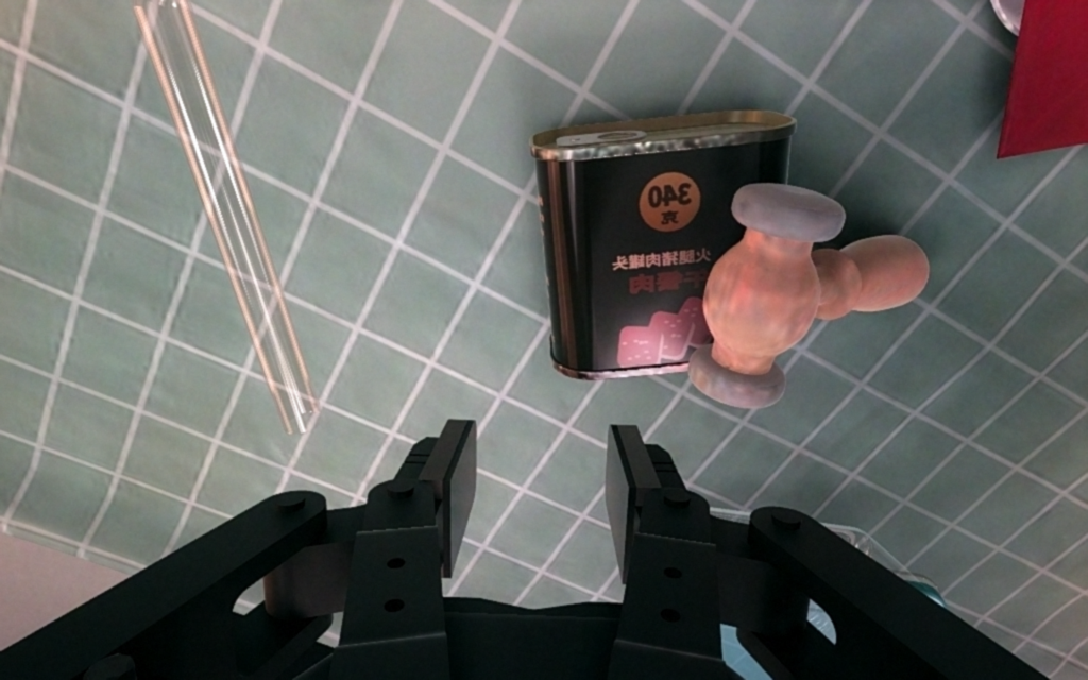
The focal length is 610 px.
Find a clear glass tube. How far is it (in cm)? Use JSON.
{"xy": [227, 190], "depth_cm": 24.6}
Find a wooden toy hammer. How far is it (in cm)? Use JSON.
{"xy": [767, 318], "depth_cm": 19.9}
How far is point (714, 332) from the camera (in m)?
0.215
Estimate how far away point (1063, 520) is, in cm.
36.2
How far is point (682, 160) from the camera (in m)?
0.213
